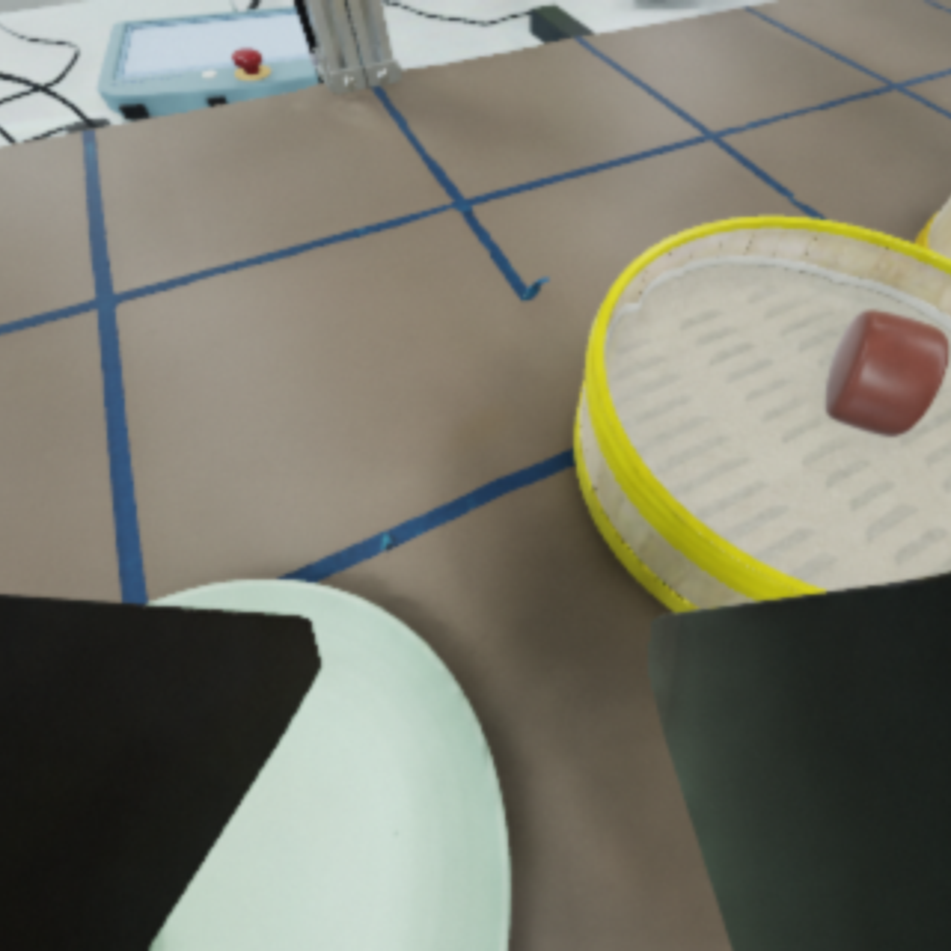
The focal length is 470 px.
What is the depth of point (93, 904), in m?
0.045
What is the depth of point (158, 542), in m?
0.224
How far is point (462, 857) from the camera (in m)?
0.157
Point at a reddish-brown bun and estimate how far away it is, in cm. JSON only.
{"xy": [887, 355], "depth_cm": 20.5}
